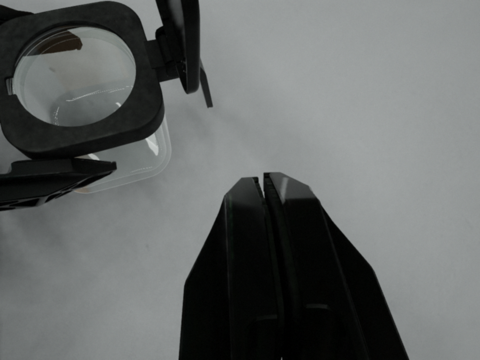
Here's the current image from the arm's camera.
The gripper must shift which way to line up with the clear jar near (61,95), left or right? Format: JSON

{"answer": "left"}

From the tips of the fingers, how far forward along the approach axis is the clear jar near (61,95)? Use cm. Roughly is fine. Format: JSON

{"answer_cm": 16}

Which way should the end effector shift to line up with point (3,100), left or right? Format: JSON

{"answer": "left"}

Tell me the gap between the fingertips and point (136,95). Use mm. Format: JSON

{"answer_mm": 108}

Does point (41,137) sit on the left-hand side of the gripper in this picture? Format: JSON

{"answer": true}

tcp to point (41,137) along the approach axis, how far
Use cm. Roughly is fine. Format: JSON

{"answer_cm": 7}

